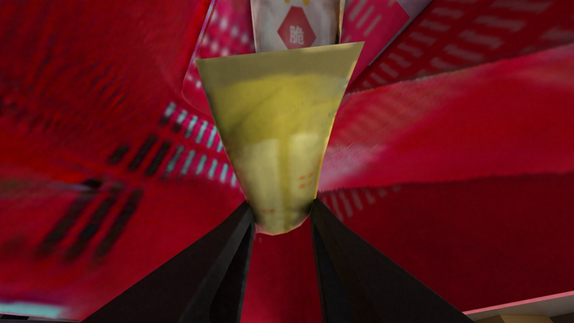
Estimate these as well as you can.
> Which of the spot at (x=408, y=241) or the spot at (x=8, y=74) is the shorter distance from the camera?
the spot at (x=8, y=74)
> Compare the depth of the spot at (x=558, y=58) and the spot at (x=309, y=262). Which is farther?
the spot at (x=309, y=262)
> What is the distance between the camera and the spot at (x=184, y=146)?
0.203 metres
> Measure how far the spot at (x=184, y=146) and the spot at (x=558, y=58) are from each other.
0.282 metres
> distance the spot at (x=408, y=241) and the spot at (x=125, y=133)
0.246 metres
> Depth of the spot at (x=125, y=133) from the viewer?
0.167 metres
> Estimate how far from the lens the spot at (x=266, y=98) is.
0.049 metres
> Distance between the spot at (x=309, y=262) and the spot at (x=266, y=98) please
0.182 metres
